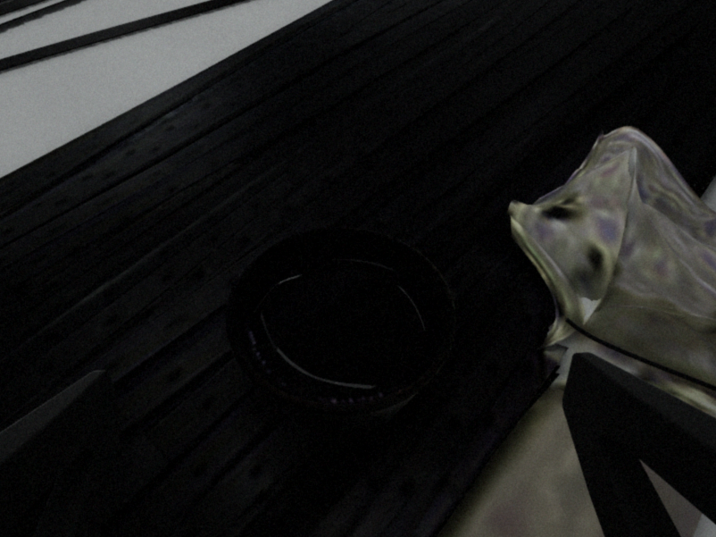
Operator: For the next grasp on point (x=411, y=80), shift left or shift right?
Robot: Right
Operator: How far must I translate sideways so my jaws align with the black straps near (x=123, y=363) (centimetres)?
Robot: 7.0 cm left
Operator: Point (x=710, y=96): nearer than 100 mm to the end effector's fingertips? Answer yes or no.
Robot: No
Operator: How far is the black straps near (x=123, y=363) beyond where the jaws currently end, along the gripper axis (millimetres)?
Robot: About 64 mm
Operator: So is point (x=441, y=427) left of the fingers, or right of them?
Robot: Right
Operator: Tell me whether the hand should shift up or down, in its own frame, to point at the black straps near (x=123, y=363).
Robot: Down
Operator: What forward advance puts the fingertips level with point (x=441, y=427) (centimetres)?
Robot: About 3.4 cm
